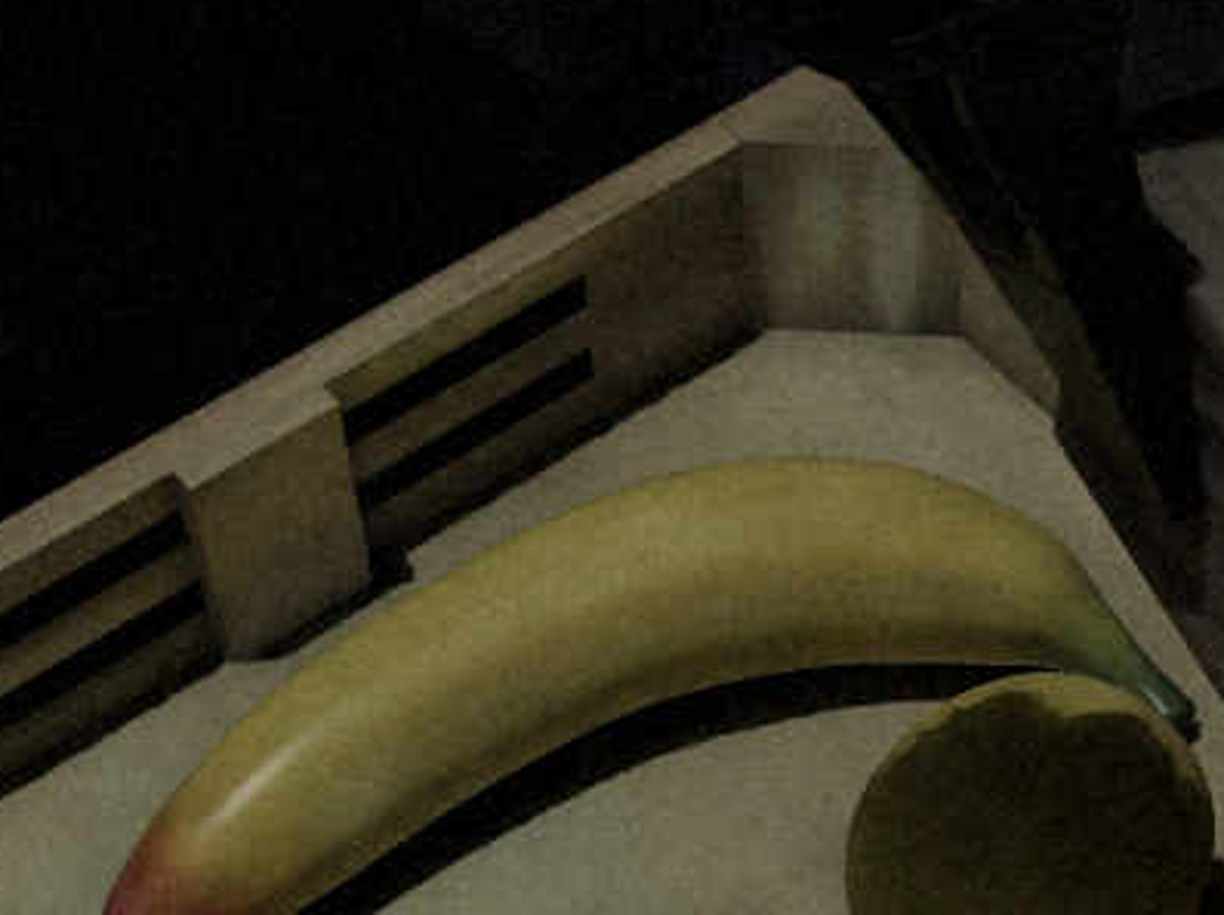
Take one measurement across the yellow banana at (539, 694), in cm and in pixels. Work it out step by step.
Actual size ≈ 15.2 cm
Opposite edges: (178, 783), (1078, 563)
Apparent size = sqrt((1078 - 178)^2 + (783 - 563)^2) = 926 px
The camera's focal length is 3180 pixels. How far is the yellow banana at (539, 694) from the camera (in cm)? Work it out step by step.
Distance from the camera = focal length * actual size / apparent size = 3180 * 15.2 / 926 = 52.2 cm
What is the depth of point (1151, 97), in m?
1.64
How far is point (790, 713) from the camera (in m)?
0.55
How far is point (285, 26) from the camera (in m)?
1.70
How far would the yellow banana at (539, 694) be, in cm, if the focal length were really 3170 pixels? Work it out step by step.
Distance from the camera = focal length * actual size / apparent size = 3170 * 15.2 / 926 = 52.0 cm
